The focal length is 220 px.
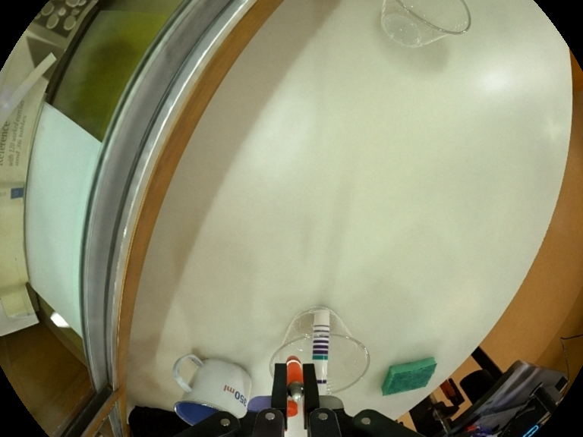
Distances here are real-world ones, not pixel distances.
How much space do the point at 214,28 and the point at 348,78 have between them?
0.146 m

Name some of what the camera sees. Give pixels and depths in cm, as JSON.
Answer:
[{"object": "green sponge", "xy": [407, 381], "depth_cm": 25.0}]

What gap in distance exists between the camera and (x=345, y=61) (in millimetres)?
188

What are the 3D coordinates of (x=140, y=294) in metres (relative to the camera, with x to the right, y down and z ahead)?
(-0.209, 0.106, 0.251)

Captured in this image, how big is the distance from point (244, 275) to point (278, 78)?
211 mm

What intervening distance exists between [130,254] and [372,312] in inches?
10.12

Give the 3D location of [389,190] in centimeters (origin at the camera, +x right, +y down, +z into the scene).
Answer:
(10.1, -2.9, 21.5)

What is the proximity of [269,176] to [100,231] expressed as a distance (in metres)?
0.156

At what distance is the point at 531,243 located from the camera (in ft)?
0.727

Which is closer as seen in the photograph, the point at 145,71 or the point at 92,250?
the point at 145,71

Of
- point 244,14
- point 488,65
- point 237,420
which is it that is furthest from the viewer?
point 488,65

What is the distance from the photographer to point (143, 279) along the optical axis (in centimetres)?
24.5

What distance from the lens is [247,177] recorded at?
21.6 cm

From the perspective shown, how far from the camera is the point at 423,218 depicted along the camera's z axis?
0.220m

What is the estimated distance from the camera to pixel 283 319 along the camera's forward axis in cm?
24.9

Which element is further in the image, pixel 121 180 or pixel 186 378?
pixel 186 378

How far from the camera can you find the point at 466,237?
0.223 meters

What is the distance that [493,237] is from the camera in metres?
0.221
